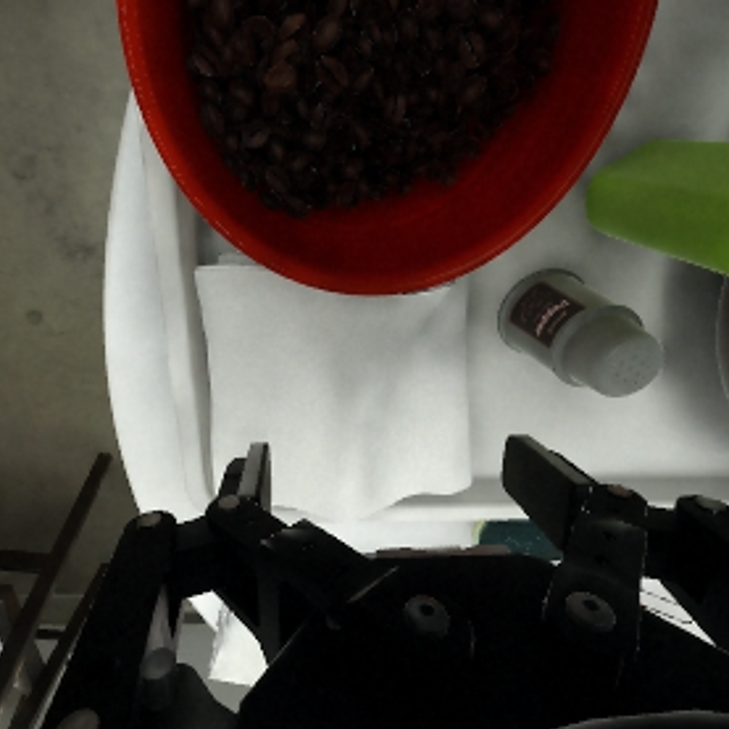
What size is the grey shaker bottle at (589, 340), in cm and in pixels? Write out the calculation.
True size ~ 7.6 cm
Opposite edges: (510, 290), (652, 380)
Size in pixels = sqrt((652 - 510)**2 + (380 - 290)**2) = 168 px
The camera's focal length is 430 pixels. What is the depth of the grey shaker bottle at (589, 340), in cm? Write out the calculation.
Depth = focal length * true size / size in pixels = 430 * 7.6 / 168 = 19.5 cm
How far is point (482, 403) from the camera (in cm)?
26.1
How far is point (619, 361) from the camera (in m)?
0.173
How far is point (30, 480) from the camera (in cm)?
119.3
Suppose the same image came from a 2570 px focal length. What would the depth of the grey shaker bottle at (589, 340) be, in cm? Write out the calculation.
Depth = focal length * true size / size in pixels = 2570 * 7.6 / 168 = 116.3 cm
